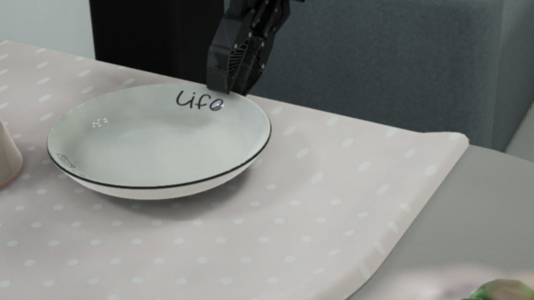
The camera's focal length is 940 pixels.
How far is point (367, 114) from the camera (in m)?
2.094
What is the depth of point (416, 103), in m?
2.023
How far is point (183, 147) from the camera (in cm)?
90.1
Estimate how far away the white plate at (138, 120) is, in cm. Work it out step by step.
Real span ≈ 20.6 cm
Edges: (46, 141), (268, 141)
Span in the image = 268 − 46 = 222 px
Depth = focal length × real span ÷ span in the image = 940 × 20.6 ÷ 222 = 87.2 cm
